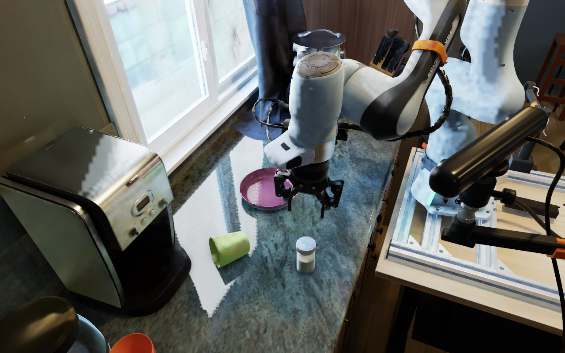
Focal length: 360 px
Prompt: Is the distance from the camera to the spot at pixel 175,148 smaller than the distance from the camera to the green plastic cup at pixel 227,245?
Response: no

Prompt: Is the distance from the camera to the spice jar at pixel 304,260 smaller than the distance from the camera to the silver coffee maker at pixel 116,242?
Response: no

Prompt: Is the distance from the camera to the silver spice rack at pixel 312,39 smaller than the distance from the camera to the spot at pixel 111,326?
Response: no

Prompt: Is the distance from the camera to the spot at pixel 51,123 smaller than the distance from the camera to the wooden knife block at pixel 382,66?
Response: yes

